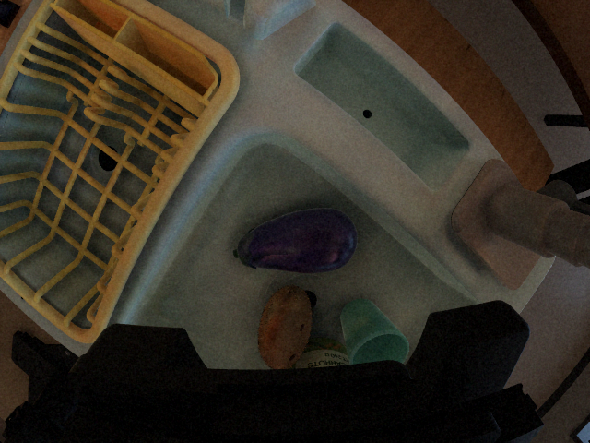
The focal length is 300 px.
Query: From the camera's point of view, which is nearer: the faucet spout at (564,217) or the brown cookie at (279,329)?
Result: The faucet spout
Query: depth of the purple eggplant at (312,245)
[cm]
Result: 16.1 centimeters
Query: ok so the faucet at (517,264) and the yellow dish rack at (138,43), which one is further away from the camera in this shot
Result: The faucet
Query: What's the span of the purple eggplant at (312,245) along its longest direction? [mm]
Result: 71 millimeters
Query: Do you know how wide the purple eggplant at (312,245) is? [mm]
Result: 35 millimeters
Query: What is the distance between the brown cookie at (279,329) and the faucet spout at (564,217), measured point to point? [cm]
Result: 16.1 centimeters
